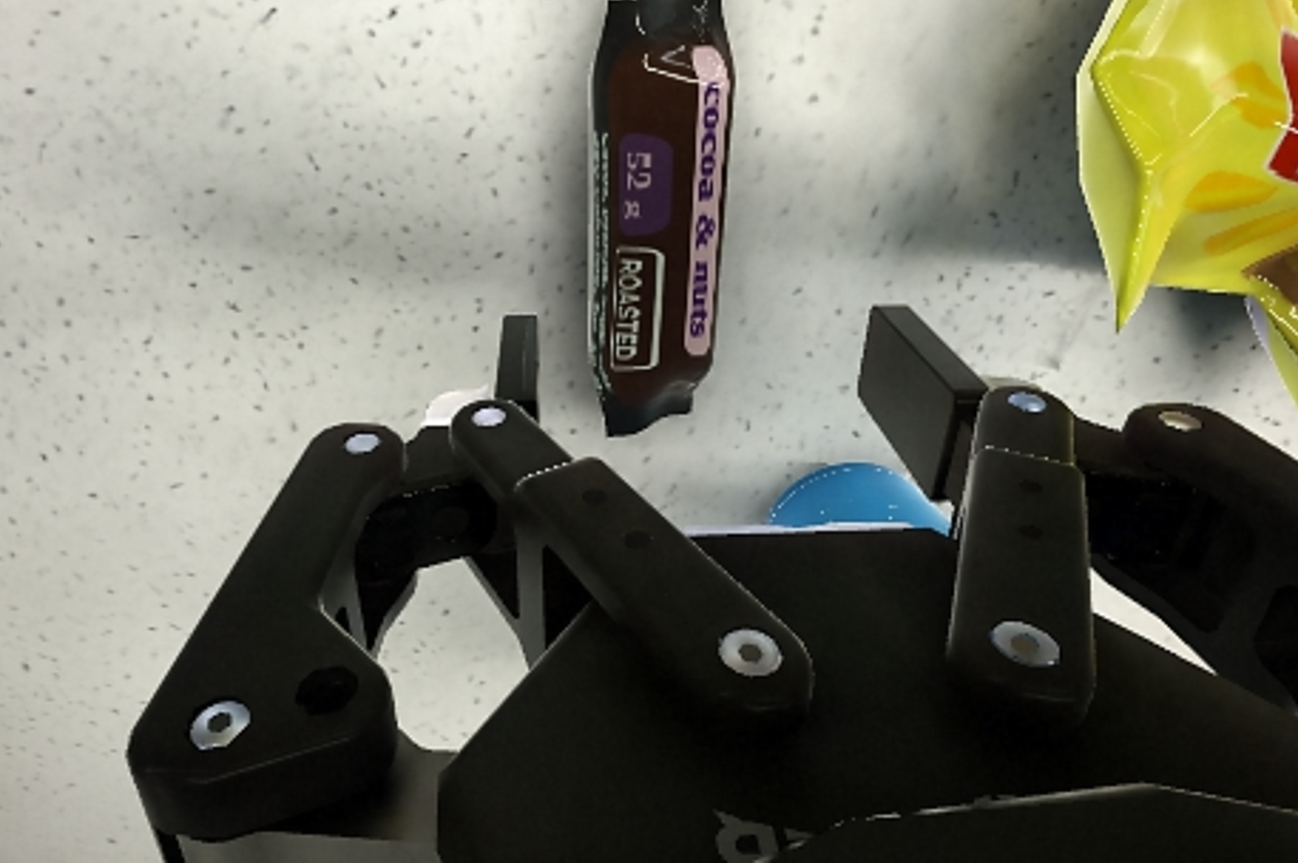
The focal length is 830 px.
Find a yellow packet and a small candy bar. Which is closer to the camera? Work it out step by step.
Yellow packet: pixel (1191, 134), depth: about 17.1 cm
Small candy bar: pixel (637, 112), depth: about 20.7 cm
Comparison: 17.1 < 20.7
Answer: yellow packet
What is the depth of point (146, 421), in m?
0.273
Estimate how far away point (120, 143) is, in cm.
23.2
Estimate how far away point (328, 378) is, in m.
0.266
